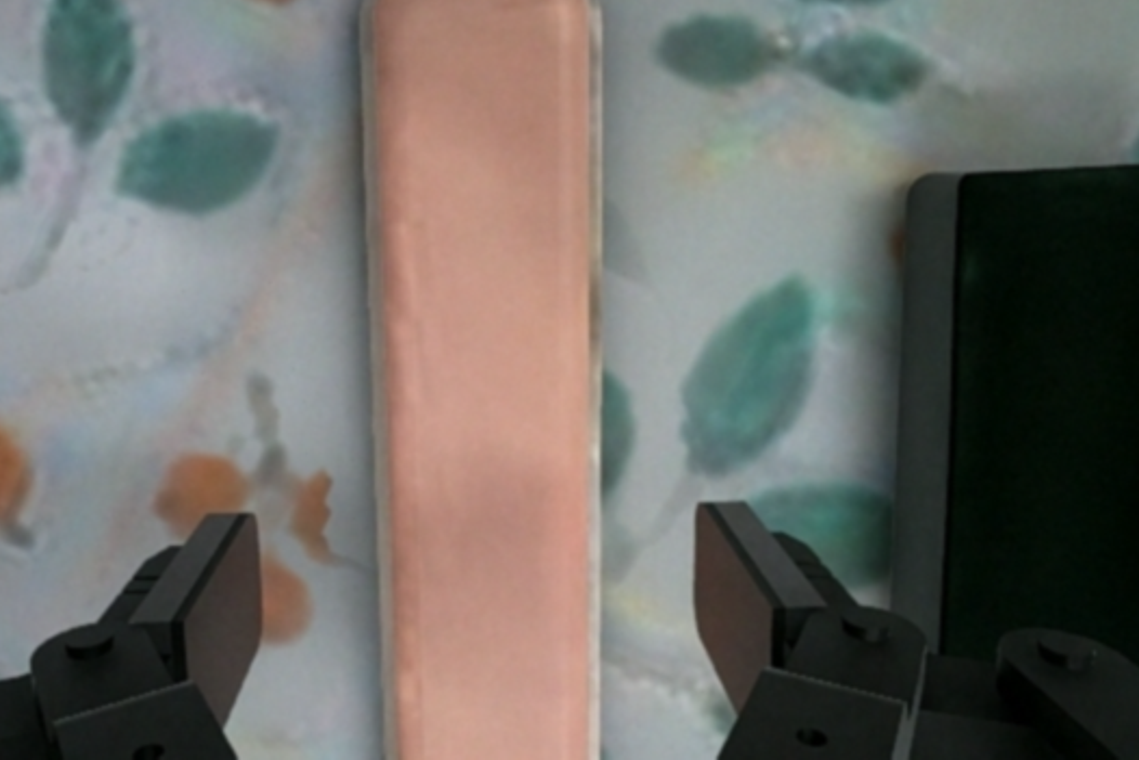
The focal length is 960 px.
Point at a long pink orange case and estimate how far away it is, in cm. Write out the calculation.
Pixel: (520, 650)
Opposite edges: (385, 363), (588, 363)
Span in the image = 588 - 385 = 203 px
True span ≈ 4.2 cm
Distance = focal length × true span / span in the image = 960 × 4.2 / 203 = 19.9 cm
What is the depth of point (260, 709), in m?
0.23
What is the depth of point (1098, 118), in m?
0.21
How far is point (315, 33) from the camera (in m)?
0.21
